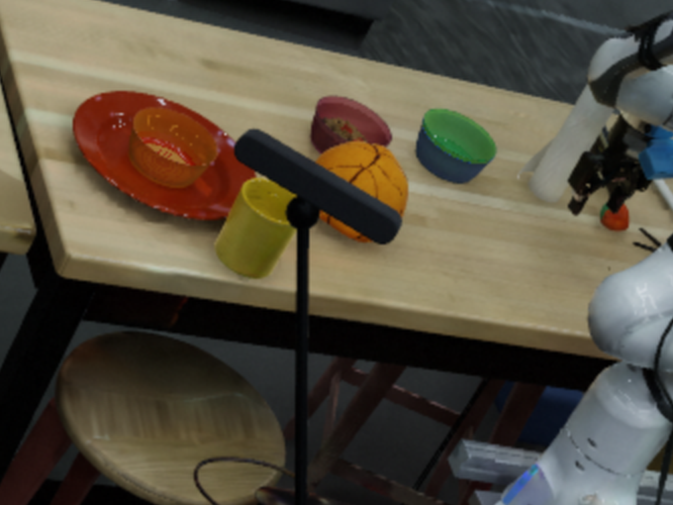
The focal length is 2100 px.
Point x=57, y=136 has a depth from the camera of 2.70 m.
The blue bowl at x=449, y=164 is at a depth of 3.02 m.
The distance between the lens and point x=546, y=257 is 3.01 m.
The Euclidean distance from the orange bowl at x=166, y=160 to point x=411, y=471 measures 1.62 m.
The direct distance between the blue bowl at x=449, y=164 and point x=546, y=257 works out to 0.19 m.
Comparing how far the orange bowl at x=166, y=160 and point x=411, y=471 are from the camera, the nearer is the orange bowl at x=166, y=160.
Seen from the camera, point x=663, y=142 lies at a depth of 2.88 m.
